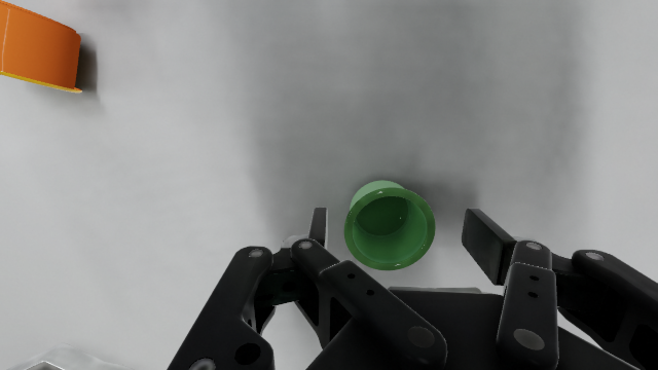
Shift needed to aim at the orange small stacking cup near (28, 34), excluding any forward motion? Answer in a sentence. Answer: To face the orange small stacking cup near (28, 34) head-on, the hand should translate 18.4 centimetres to the left and 9.5 centimetres up.
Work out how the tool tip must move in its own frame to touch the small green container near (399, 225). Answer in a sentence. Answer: For the jaws to reach the small green container near (399, 225), they need to travel 1.4 centimetres to the right, 2.4 centimetres down and 3.6 centimetres forward.
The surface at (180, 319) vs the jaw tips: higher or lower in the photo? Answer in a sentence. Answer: In the photo, the surface at (180, 319) appears lower than the jaw tips.
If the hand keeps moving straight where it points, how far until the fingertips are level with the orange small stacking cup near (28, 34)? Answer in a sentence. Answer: Depth-wise, along the approach, the orange small stacking cup near (28, 34) lies in front of the fingers by 0.6 centimetres.
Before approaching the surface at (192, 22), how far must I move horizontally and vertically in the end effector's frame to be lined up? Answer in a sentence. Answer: In the end effector's frame, pointing the fingers straight at the surface at (192, 22) calls for a shift of 11.8 centimetres to the left and 10.6 centimetres up.
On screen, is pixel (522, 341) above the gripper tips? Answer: Nope.
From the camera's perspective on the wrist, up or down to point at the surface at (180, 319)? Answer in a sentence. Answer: Per the wrist feed, pointing the jaws at the surface at (180, 319) needs a move down.
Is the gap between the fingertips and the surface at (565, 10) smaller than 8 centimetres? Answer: Nope.
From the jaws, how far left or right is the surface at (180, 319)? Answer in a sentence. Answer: The sideways correction needed to align the end effector with the surface at (180, 319) is 15.9 centimetres to the left.
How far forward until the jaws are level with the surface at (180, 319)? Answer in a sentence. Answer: The remaining forward travel before the fingers are even with the surface at (180, 319) is 3.7 centimetres.
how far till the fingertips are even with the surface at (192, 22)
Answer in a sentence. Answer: Ignoring sideways offset, the surface at (192, 22) is ahead of the fingertips along the gripper's axis by 4.5 centimetres.
